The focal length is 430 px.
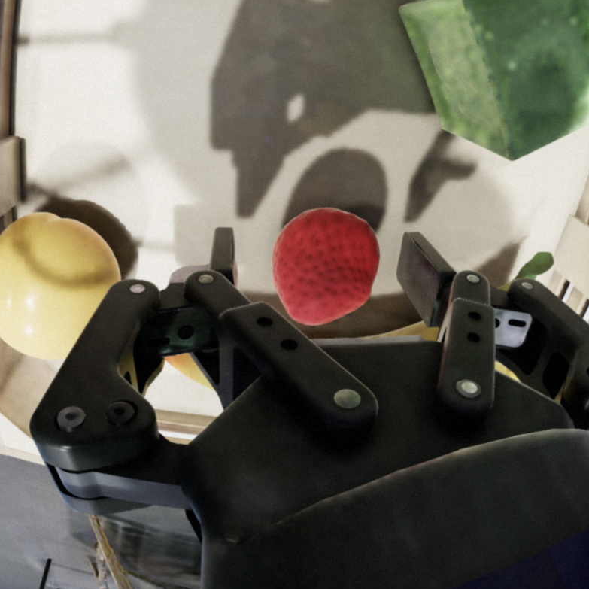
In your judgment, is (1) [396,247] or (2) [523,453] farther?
(1) [396,247]

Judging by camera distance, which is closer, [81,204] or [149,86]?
[149,86]

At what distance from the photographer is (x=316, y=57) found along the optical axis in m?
0.145

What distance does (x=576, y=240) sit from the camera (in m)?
0.192

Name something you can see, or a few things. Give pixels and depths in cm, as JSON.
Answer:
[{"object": "red strawberry", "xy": [315, 280], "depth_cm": 14.8}, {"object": "green block", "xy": [520, 63], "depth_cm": 10.5}]

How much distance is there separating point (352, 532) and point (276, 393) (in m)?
0.047

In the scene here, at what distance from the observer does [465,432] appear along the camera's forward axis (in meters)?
0.078

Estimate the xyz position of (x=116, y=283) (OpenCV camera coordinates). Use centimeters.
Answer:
(-4.8, -0.2, 10.9)

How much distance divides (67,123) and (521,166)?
0.672 ft

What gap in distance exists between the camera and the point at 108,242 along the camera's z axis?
6.92 inches

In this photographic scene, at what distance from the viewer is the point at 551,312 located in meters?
0.112

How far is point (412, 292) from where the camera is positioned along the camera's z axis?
0.523 ft

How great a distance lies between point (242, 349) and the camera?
0.093 m

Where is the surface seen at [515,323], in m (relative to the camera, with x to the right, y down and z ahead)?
(0.071, 0.011, 0.126)

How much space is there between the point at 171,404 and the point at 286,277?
0.407ft

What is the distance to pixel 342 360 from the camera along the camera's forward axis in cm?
9.6

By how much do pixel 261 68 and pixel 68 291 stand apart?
0.109 metres

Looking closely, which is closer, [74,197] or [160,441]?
[160,441]
